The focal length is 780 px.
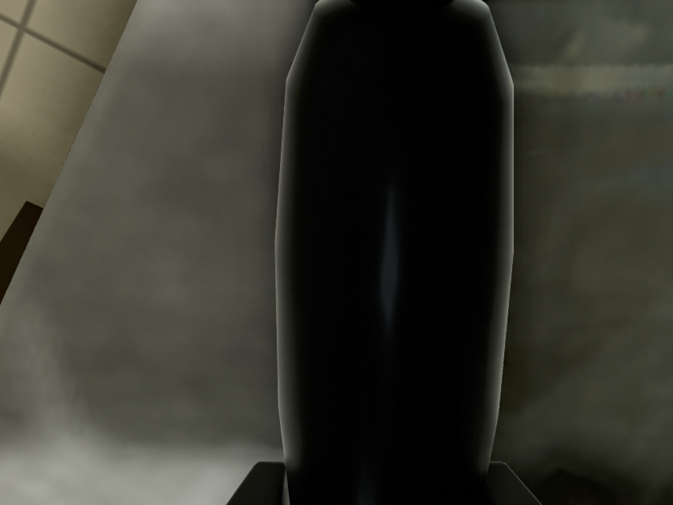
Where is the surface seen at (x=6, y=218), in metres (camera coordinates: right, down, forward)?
(-0.402, -0.041, 0.961)

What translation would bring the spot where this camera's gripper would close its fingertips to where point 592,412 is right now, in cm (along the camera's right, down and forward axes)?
(2.7, -0.8, 0.3)

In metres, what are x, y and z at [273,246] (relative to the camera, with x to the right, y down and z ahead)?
(-0.007, -0.001, 0.091)

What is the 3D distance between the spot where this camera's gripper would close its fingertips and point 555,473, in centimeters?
2.6

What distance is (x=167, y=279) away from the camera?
3.70 inches

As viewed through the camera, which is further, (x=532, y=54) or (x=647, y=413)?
(x=647, y=413)

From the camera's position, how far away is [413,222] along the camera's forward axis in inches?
2.43

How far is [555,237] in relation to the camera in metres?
0.090

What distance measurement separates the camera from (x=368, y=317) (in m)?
0.066

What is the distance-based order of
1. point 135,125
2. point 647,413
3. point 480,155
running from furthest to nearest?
1. point 647,413
2. point 135,125
3. point 480,155

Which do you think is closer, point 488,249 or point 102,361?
point 488,249

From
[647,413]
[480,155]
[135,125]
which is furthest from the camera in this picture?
[647,413]

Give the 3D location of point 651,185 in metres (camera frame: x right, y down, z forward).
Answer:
(0.034, -0.007, 0.085)

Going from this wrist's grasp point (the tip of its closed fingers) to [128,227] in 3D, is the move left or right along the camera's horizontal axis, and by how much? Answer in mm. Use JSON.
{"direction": "left", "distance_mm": 32}

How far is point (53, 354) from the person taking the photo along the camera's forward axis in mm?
102

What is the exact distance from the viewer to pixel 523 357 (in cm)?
10.1

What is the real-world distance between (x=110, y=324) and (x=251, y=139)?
3.2 centimetres

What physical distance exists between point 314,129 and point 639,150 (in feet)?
0.132

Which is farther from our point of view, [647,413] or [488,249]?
[647,413]

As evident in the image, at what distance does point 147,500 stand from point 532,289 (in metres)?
0.066

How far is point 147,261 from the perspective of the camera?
0.093 m

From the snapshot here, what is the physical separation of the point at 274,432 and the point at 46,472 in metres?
0.035

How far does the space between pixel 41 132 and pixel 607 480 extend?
34.63 inches

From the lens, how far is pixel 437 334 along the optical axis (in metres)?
0.067

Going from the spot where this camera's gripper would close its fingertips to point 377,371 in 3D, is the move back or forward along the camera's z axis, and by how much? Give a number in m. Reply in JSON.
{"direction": "back", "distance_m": 0.035}

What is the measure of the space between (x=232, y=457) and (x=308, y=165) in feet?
0.206

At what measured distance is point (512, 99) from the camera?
2.51 inches
